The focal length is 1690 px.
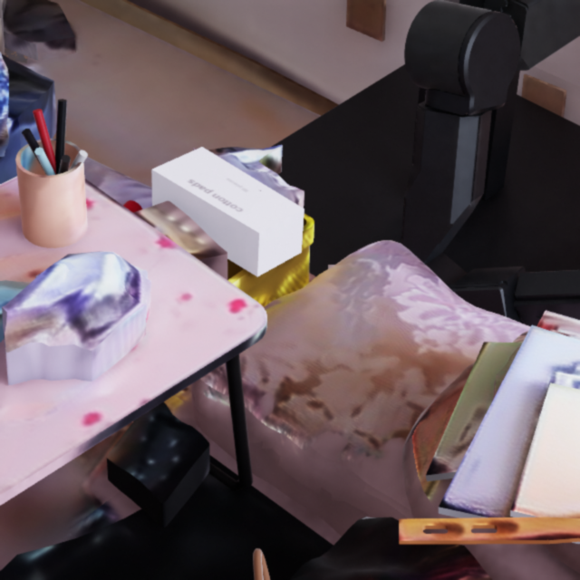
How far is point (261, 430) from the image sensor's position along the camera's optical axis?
192.5cm

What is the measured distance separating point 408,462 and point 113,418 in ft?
1.076

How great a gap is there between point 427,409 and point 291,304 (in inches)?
10.91

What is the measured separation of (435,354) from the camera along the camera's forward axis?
6.454 ft

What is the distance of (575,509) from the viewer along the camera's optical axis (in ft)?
5.124

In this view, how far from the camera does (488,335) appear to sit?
200.6 centimetres

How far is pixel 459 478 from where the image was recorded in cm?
160.8

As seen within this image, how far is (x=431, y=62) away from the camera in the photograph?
2214 millimetres

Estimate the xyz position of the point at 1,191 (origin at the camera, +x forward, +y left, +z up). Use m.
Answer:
(1.929, 0.329, 0.112)

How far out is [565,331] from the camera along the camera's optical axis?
1765 mm

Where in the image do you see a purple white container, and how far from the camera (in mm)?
(71, 335), 1673 mm

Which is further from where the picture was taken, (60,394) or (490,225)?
(490,225)

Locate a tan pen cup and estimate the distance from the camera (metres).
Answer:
(49,169), 1.806 metres

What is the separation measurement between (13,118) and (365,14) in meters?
1.003

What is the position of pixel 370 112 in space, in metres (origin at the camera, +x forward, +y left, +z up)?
(2.864, -0.136, 0.300)

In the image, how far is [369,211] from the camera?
2659 mm

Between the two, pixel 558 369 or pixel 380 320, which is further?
pixel 380 320

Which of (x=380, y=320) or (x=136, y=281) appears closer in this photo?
(x=136, y=281)

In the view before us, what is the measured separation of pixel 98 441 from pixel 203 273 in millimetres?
263
